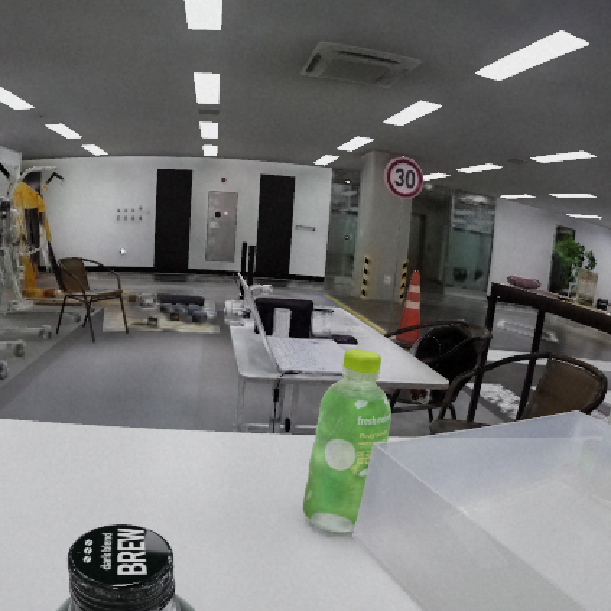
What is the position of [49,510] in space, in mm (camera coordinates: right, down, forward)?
(-218, 175, 337)

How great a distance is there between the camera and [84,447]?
0.467 meters

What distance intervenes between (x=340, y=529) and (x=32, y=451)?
1.107ft

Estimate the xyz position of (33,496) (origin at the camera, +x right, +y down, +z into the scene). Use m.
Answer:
(-0.244, 0.170, 0.353)

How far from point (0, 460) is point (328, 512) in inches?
13.49

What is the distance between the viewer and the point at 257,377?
1152 mm

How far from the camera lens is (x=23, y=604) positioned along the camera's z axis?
224 mm

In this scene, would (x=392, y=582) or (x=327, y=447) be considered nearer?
(x=392, y=582)

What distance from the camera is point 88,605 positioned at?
0.387ft

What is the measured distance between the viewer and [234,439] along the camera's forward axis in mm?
543

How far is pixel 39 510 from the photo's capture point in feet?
1.094

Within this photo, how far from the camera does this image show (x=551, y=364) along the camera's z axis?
1720 millimetres

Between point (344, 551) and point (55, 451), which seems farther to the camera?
point (55, 451)

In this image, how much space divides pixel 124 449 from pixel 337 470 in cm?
25.4

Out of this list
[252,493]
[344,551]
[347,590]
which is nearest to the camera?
[347,590]

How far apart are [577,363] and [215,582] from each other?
1.745 m

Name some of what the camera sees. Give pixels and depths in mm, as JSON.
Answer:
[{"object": "translucent white bin", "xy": [487, 549], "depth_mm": 241}, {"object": "green bottle", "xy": [335, 503], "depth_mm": 367}, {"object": "chair", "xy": [585, 395], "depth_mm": 1514}]

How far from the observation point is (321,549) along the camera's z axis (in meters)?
0.348
